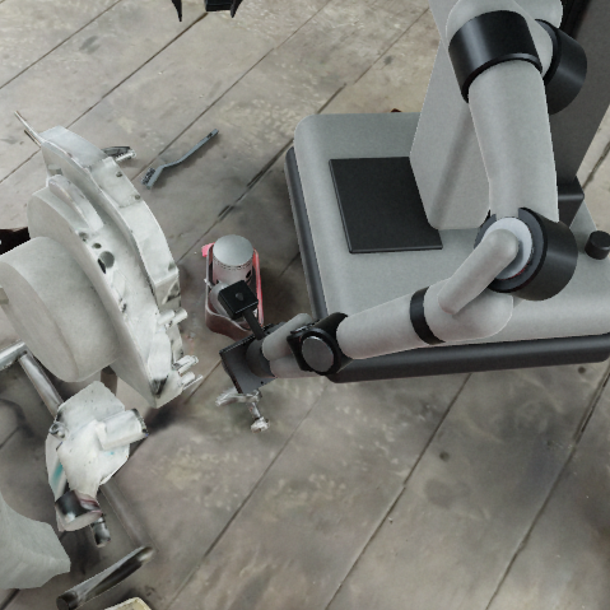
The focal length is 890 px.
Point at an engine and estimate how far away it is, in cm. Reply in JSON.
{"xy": [45, 273], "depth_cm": 97.6}
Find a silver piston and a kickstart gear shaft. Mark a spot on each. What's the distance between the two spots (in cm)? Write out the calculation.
Silver piston: at (231, 250), depth ≈ 146.3 cm
Kickstart gear shaft: at (233, 396), depth ≈ 135.8 cm
Gap in the image plane ≈ 23.7 cm
Depth gap = 146.3 - 135.8 = 10.5 cm
Distance = √(gap in the image plane² + depth gap²) = √(23.7² + 10.5²) = 25.9 cm
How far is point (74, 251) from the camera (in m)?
0.976
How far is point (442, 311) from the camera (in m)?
0.925
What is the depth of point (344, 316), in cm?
108.2
